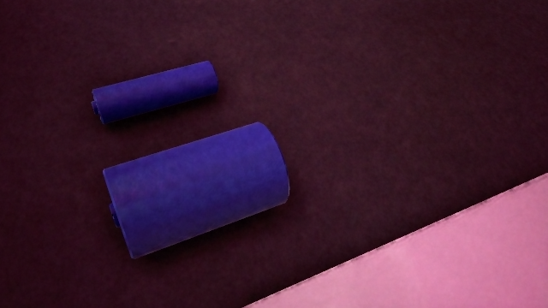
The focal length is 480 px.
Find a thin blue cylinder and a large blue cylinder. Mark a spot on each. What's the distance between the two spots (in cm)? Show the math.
Thin blue cylinder: at (191, 76), depth ~ 19.5 cm
Large blue cylinder: at (186, 208), depth ~ 15.4 cm
Gap across the image ~ 5.0 cm
Depth gap = 19.5 - 15.4 = 4.1 cm
Straight-line distance = sqrt(gap across the image**2 + depth gap**2) = sqrt(5.0**2 + 4.1**2) = 6.5 cm
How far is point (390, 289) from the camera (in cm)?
17.5
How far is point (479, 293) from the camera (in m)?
0.18
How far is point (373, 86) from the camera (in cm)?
22.7
